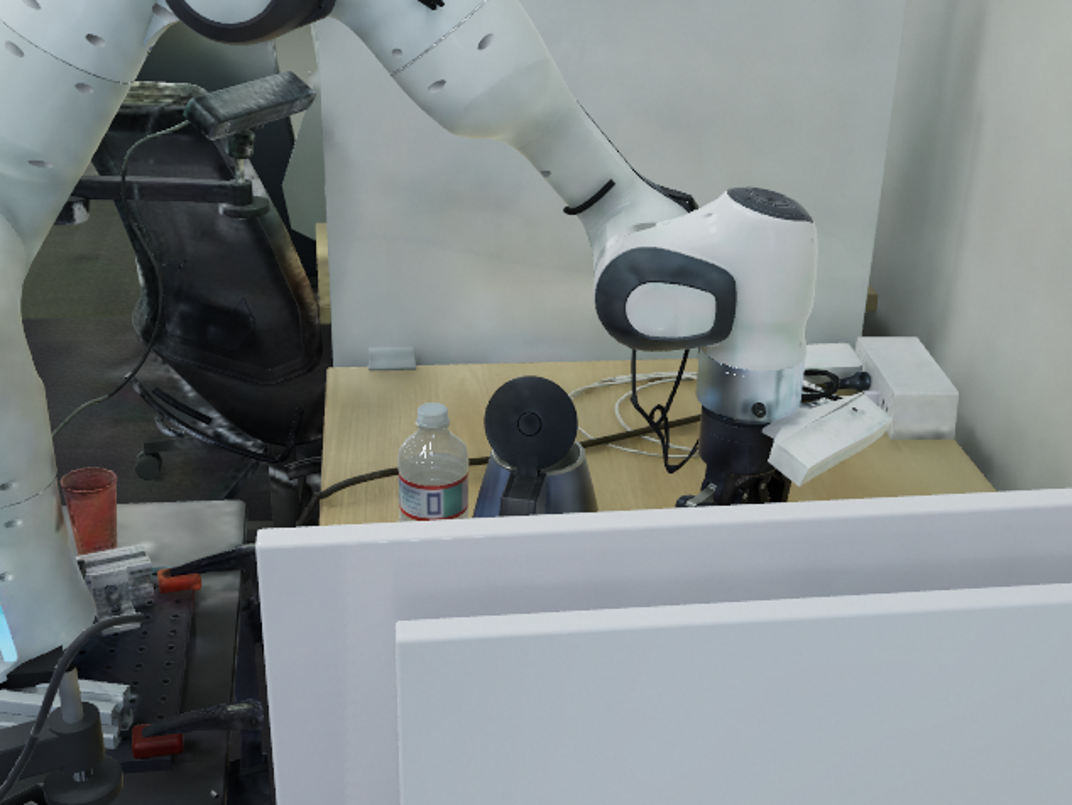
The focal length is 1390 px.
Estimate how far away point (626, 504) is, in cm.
147.9
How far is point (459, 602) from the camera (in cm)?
49.5
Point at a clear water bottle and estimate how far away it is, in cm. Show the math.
Position in the image: (425, 482)
Endpoints: (399, 472), (468, 470)
Size in the image = sqrt((468 - 399)**2 + (472 - 470)**2) = 69 px
Physical size ~ 6.1 cm
Depth = focal length * physical size / size in the image = 1390 * 6.1 / 69 = 122.9 cm
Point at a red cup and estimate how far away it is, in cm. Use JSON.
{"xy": [83, 501], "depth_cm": 136.2}
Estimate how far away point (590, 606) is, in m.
0.505
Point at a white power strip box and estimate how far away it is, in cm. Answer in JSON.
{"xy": [922, 416], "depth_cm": 163.6}
